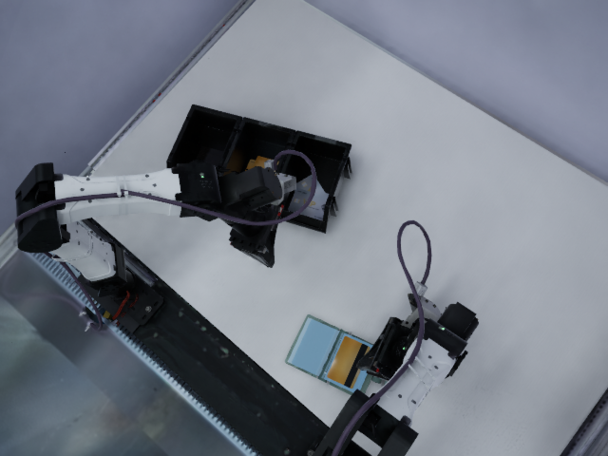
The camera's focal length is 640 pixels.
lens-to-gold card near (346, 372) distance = 1.21 m
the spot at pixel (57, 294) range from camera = 1.37 m
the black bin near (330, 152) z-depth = 1.35 m
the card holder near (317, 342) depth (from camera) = 1.25 m
